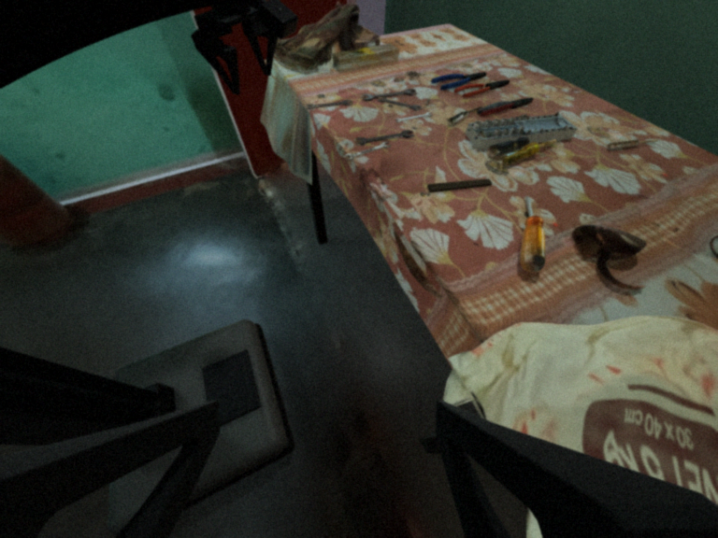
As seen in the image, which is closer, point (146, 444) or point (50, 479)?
point (50, 479)

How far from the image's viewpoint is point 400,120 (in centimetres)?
58.0

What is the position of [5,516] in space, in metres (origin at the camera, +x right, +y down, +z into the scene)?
(-0.060, 0.042, 0.046)

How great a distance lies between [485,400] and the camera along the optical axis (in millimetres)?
263

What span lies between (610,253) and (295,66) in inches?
31.87

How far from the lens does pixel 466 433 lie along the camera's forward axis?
8.1 cm

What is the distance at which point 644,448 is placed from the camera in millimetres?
198

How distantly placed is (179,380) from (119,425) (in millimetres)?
260

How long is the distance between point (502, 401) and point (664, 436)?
0.344ft

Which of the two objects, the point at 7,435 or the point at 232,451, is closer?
the point at 7,435

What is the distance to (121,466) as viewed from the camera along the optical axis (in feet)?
0.219

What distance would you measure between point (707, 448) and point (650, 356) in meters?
0.065

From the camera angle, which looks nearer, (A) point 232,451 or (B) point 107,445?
(B) point 107,445

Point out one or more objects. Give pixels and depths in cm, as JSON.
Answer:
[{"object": "flat dark brown bar", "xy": [480, 183], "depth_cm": 46.0}, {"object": "orange screwdriver", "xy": [536, 254], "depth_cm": 34.6}, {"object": "brown bag", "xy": [340, 32], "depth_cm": 72.6}, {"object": "clear plastic box", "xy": [380, 51], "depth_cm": 72.5}, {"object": "black thick screwdriver", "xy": [524, 141], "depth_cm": 50.8}]

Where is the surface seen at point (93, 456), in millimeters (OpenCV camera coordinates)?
(-59, 42, 60)

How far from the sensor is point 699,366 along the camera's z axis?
0.667ft

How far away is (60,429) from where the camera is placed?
1.728 ft

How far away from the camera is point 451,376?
29.0cm
